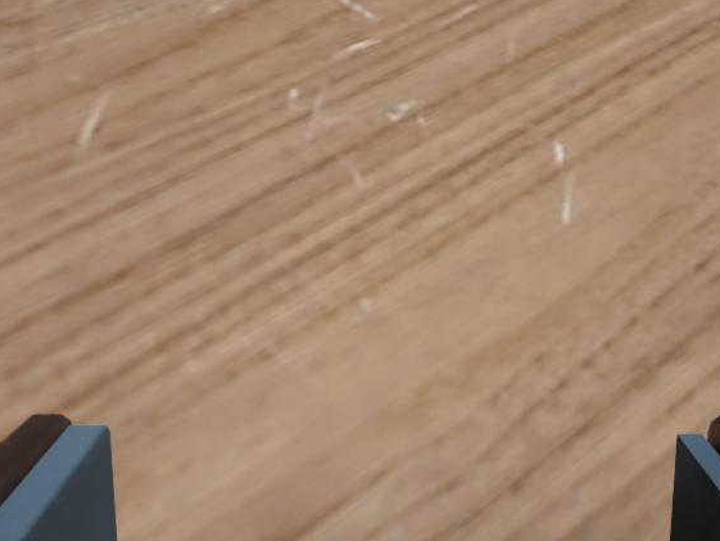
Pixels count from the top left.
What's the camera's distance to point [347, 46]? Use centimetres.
22.1 centimetres, roughly.
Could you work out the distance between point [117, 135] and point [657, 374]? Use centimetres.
I'd say 11.4 centimetres.
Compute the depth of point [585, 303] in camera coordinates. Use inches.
Close to 6.9 inches.
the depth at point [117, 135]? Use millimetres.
Looks like 194 millimetres.
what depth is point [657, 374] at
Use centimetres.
I'd say 16.7 centimetres.
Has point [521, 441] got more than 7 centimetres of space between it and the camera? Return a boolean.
True
